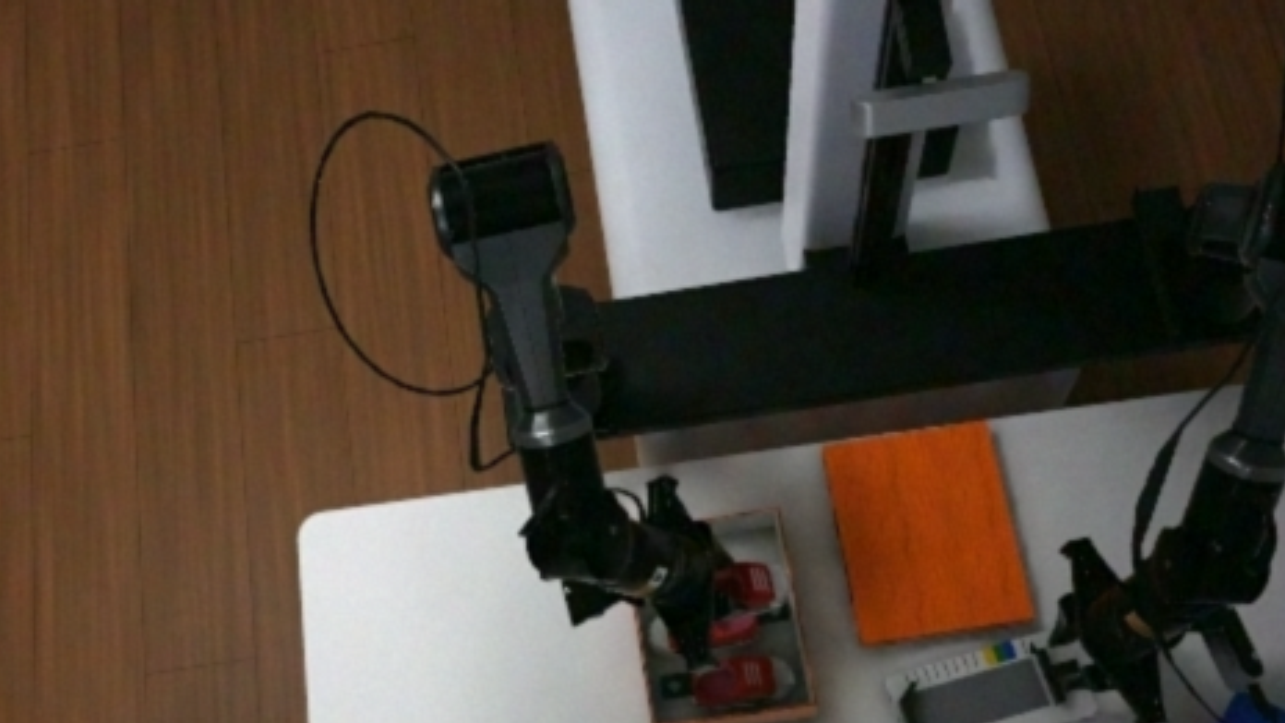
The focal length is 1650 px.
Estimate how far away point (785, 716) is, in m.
1.46
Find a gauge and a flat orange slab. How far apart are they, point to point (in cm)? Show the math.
Gauge: pixel (1020, 704), depth ≈ 145.6 cm
Flat orange slab: pixel (959, 552), depth ≈ 149.7 cm
Offset in the image plane ≈ 14.0 cm
Depth offset = 149.7 - 145.6 = 4.1 cm
Straight-line distance = sqrt(offset in the image plane^2 + depth offset^2) = sqrt(14.0^2 + 4.1^2) = 14.6 cm
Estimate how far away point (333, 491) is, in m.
2.42
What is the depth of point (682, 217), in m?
1.81
